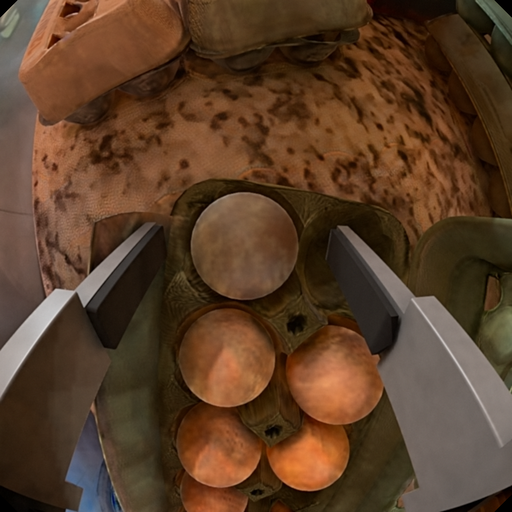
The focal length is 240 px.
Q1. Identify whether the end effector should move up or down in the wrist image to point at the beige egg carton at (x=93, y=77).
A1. Up.

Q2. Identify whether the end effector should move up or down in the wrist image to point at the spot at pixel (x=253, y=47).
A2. Up.

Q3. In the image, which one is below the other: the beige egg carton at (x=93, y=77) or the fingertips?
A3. The fingertips appear below the beige egg carton at (x=93, y=77) in the image.

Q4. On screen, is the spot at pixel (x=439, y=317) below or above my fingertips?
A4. In the photo, the spot at pixel (x=439, y=317) is below the fingertips.

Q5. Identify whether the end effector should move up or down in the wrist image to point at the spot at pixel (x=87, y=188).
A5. Up.

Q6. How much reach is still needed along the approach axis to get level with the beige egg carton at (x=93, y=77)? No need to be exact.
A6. Looks like 5 centimeters.

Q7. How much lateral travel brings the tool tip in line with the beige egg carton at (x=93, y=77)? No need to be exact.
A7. Best guess: 8 centimeters left.

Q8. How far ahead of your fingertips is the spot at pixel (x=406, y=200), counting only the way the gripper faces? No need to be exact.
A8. Something like 6 centimeters.

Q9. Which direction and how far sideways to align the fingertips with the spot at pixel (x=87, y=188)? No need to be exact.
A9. Estimate: 11 centimeters left.

